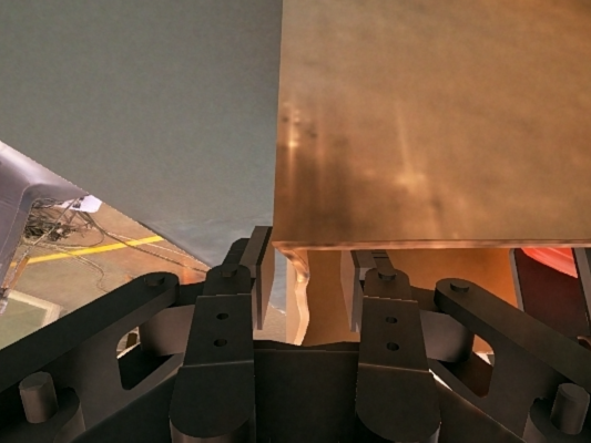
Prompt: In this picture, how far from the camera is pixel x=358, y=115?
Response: 4.9 in

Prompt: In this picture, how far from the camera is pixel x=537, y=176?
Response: 4.4 in

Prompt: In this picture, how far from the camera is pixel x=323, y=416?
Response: 2.7 in

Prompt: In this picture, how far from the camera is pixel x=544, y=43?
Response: 5.4 in

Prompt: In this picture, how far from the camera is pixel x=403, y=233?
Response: 4.1 in

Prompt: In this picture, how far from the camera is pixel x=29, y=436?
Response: 2.9 in

